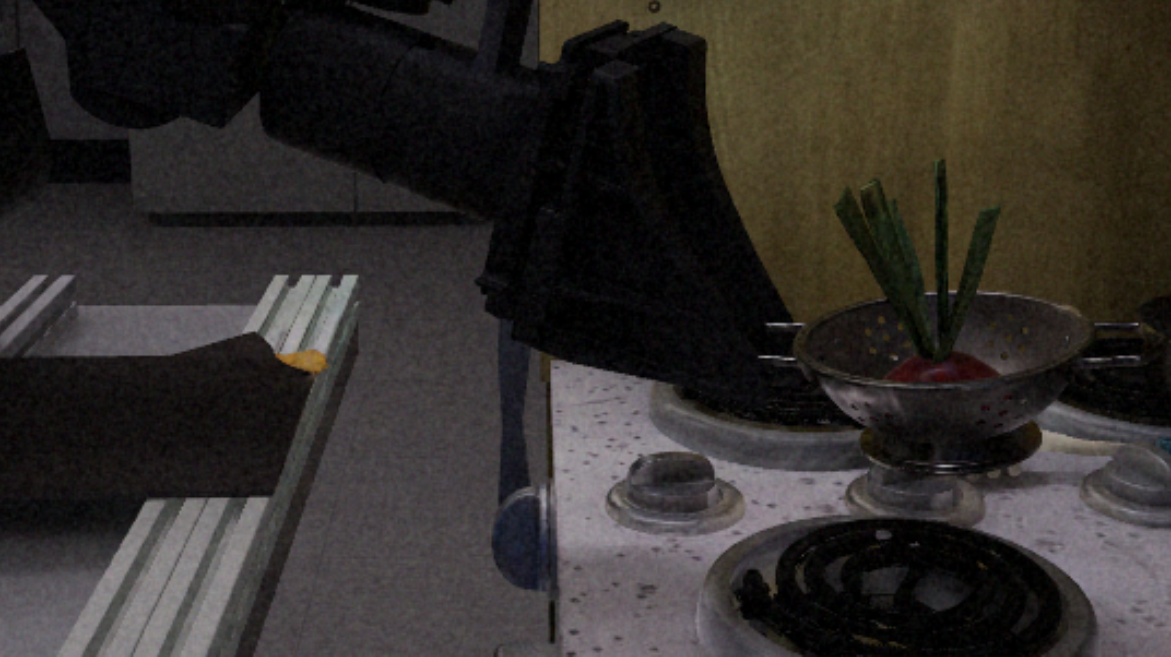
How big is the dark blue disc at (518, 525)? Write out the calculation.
True size ≈ 4.5 cm
Endpoints: (518, 489), (518, 586)
Size in the image = 586 − 489 = 97 px
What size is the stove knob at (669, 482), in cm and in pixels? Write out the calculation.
True size ≈ 3.6 cm
Endpoints: (625, 482), (716, 482)
Size in the image = 716 − 625 = 91 px
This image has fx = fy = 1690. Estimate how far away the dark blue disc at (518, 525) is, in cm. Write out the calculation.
Depth = focal length × true size ÷ size in the image = 1690 × 4.5 ÷ 97 = 78.4 cm
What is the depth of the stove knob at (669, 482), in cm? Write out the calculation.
Depth = focal length × true size ÷ size in the image = 1690 × 3.6 ÷ 91 = 66.9 cm
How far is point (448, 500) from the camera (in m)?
2.14
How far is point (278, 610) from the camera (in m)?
1.85
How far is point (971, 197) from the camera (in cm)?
82.9
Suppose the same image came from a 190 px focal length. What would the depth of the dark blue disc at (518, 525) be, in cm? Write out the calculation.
Depth = focal length × true size ÷ size in the image = 190 × 4.5 ÷ 97 = 8.8 cm
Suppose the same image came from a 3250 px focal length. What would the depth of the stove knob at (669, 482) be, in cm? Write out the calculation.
Depth = focal length × true size ÷ size in the image = 3250 × 3.6 ÷ 91 = 128.6 cm
